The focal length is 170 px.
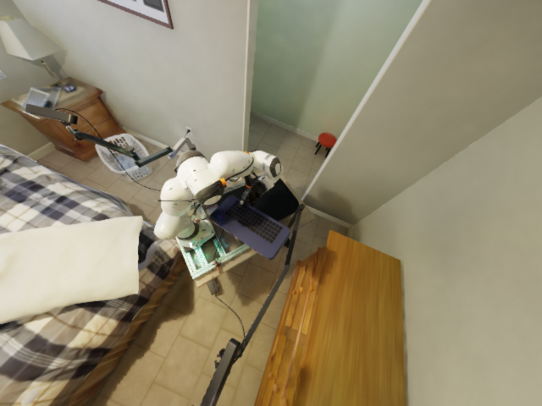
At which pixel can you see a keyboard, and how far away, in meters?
(253,233), 0.797 meters

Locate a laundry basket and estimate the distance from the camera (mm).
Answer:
(112, 169), 1874 mm

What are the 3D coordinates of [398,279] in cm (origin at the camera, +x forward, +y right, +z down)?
(115.1, 84.4, 50.7)

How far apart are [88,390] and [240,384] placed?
1.018 m

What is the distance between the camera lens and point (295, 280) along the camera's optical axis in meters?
1.755

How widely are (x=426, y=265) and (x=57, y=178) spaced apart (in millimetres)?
2646

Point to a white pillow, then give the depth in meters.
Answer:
(91, 254), 0.980 meters

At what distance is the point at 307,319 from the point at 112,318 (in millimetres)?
1179

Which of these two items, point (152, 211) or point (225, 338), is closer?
point (225, 338)

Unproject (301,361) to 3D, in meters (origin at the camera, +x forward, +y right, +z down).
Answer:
(0.858, 0.153, 0.784)

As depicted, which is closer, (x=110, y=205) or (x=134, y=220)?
(x=134, y=220)

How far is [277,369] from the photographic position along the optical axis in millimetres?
1221

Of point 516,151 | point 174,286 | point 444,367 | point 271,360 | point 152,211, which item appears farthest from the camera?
point 152,211

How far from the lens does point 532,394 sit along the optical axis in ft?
1.805

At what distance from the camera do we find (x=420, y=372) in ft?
2.832

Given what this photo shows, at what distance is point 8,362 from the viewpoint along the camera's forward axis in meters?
0.792

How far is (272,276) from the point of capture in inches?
72.65

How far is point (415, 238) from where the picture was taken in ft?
4.019

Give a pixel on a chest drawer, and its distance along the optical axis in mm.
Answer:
[305,288], 1357 mm

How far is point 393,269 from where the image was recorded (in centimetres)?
118.2

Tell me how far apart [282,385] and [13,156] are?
2.490 m
